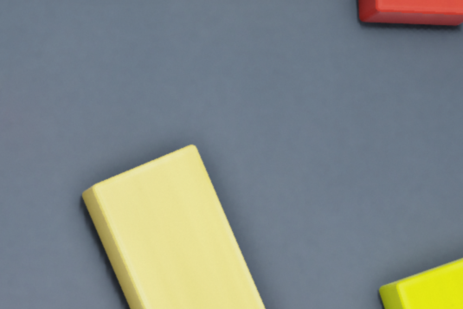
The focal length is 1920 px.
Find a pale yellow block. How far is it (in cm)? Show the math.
Pixel: (186, 295)
Opposite edges: (126, 300), (240, 251)
Size in the image = √((240 − 126)² + (300 − 251)²) = 124 px
Physical size ≈ 3.2 cm
Distance from the camera = focal length × physical size / size in the image = 1920 × 3.2 / 124 = 49.5 cm
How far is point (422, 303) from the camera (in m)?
0.52
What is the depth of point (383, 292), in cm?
52.4
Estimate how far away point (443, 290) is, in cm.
51.7
